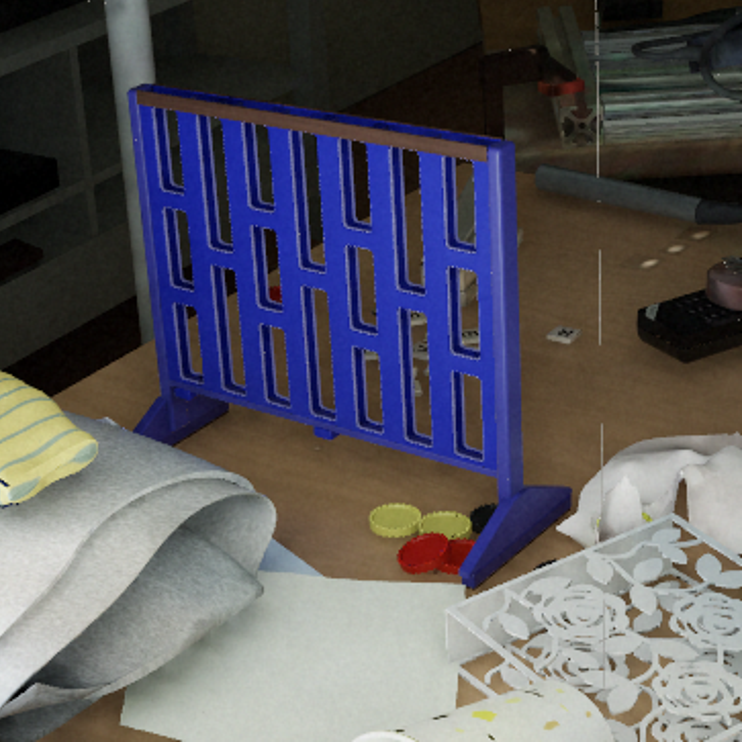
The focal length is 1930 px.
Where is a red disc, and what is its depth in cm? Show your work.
Pixel: (418, 557)
Endpoints: (398, 561), (449, 544)
Span in the image = sqrt((449 - 398)^2 + (561 - 544)^2) = 54 px
True span ≈ 3.0 cm
Depth = focal length * true span / span in the image = 1930 * 3.0 / 54 = 107.2 cm
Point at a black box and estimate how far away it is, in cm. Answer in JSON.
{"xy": [5, 258], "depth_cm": 299.1}
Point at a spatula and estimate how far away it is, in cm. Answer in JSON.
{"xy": [585, 180], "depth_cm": 158.8}
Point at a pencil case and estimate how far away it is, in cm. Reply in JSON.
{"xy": [9, 458], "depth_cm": 98.6}
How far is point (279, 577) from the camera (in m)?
1.08
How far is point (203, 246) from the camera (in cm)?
117.1
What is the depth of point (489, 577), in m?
1.08
